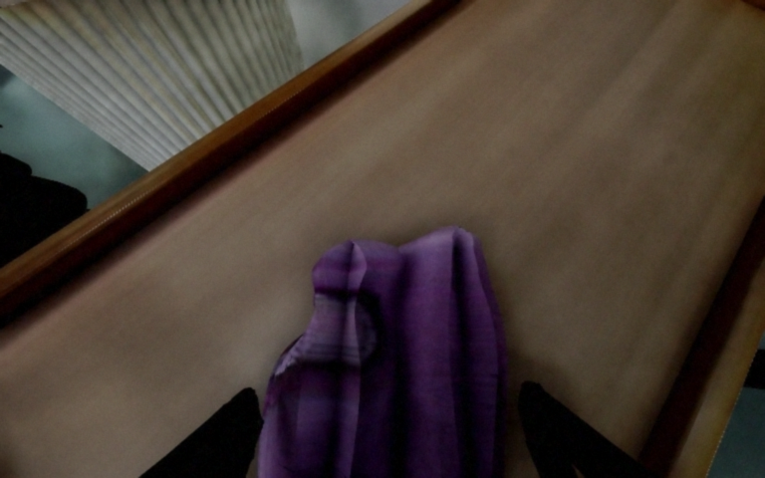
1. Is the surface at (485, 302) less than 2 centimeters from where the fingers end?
no
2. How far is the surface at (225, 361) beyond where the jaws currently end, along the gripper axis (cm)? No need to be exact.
approx. 3 centimeters
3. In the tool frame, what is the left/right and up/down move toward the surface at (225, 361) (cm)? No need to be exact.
8 centimeters left / 2 centimeters down
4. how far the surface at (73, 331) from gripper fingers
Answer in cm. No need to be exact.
approx. 17 centimeters
